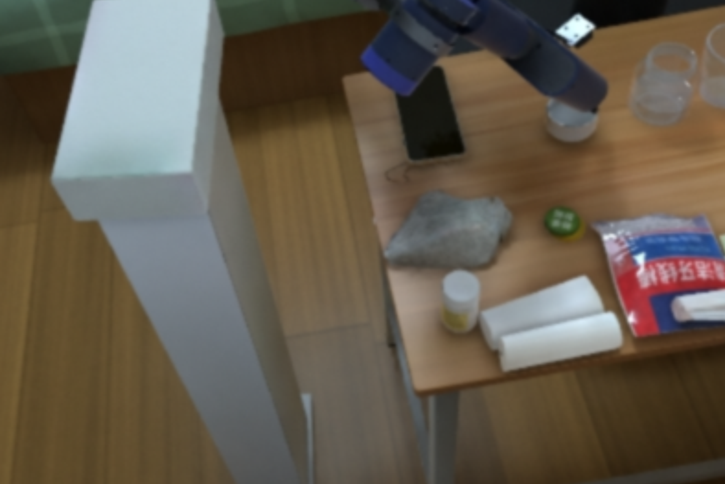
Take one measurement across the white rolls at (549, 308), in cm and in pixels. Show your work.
Real span ≈ 12.8 cm
Edges: (482, 332), (597, 292)
Span in the image = sqrt((597 - 482)^2 + (332 - 292)^2) = 122 px
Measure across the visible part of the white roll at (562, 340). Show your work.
Real span ≈ 12.3 cm
Edges: (500, 355), (620, 328)
Span in the image = sqrt((620 - 500)^2 + (355 - 328)^2) = 123 px
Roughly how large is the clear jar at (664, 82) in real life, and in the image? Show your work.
Real span ≈ 10.1 cm
Edges: (651, 124), (678, 44)
Span in the image = sqrt((678 - 651)^2 + (124 - 44)^2) = 84 px
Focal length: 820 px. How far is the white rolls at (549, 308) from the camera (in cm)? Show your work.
Distance = focal length * real span / span in the image = 820 * 12.8 / 122 = 86.0 cm
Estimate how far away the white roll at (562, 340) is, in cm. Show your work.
Distance = focal length * real span / span in the image = 820 * 12.3 / 123 = 82.0 cm
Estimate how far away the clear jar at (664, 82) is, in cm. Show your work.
Distance = focal length * real span / span in the image = 820 * 10.1 / 84 = 98.6 cm
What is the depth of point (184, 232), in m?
0.793
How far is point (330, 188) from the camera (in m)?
1.975
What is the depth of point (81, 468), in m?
1.624
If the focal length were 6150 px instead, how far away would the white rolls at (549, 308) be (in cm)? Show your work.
Distance = focal length * real span / span in the image = 6150 * 12.8 / 122 = 645.2 cm
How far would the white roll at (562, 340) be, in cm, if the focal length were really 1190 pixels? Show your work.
Distance = focal length * real span / span in the image = 1190 * 12.3 / 123 = 119.0 cm
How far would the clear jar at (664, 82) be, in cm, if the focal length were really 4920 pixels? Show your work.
Distance = focal length * real span / span in the image = 4920 * 10.1 / 84 = 591.6 cm
